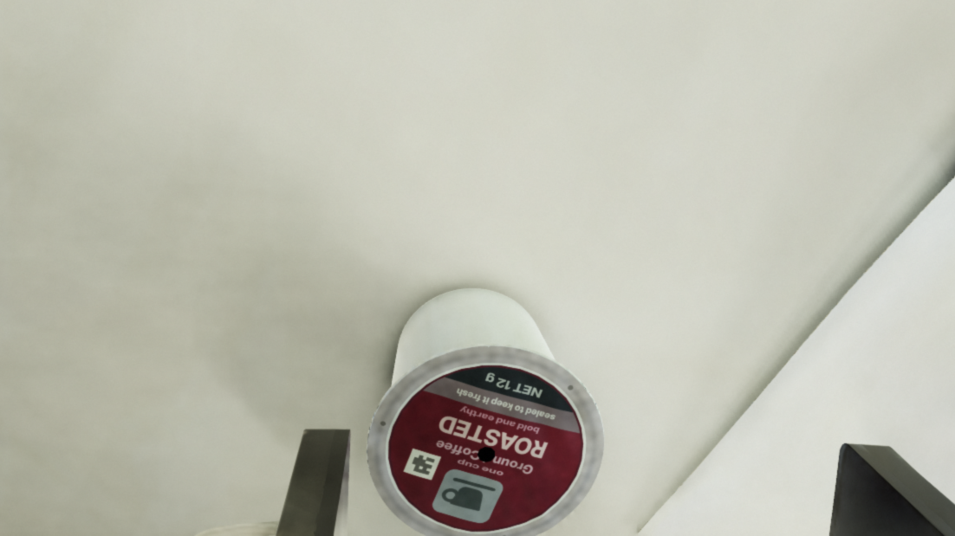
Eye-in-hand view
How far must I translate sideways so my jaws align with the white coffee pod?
0.006 m left
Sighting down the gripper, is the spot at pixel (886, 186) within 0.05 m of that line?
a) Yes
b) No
b
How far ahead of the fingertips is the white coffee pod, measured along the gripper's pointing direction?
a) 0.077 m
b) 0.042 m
b
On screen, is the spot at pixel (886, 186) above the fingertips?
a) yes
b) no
a
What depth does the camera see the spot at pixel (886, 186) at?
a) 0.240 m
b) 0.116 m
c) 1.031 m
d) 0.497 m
a
